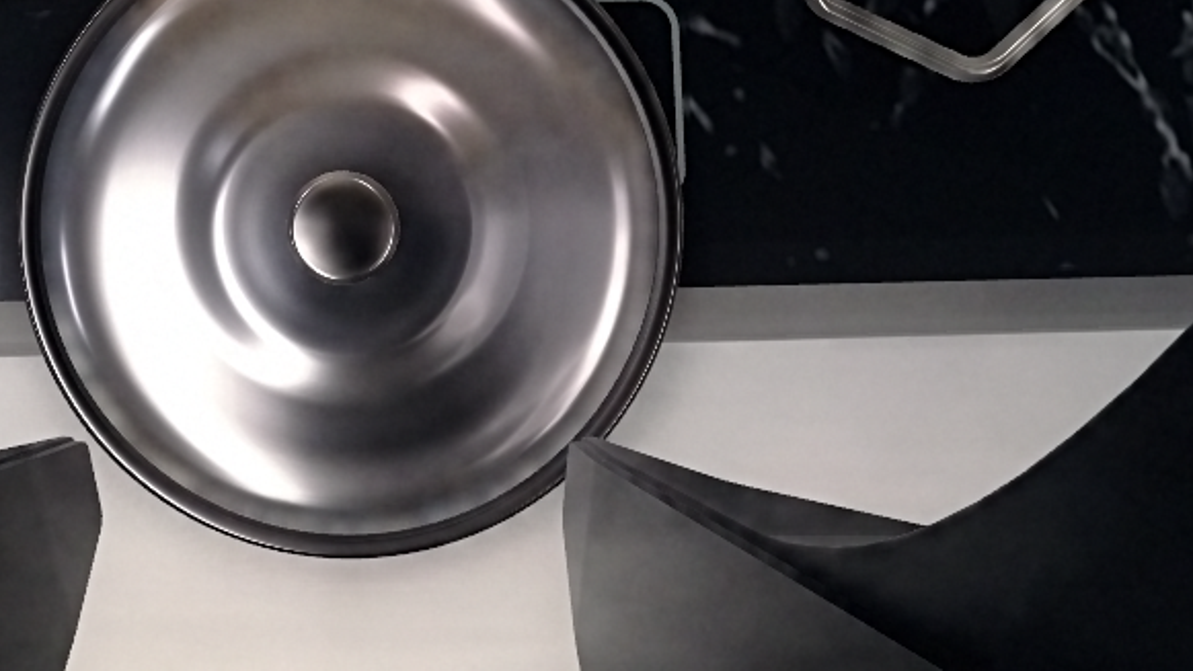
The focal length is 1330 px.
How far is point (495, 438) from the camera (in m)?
0.175
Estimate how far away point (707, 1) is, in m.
0.183
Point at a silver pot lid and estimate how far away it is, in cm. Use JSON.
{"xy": [413, 226], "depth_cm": 17.3}
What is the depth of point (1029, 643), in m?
0.040
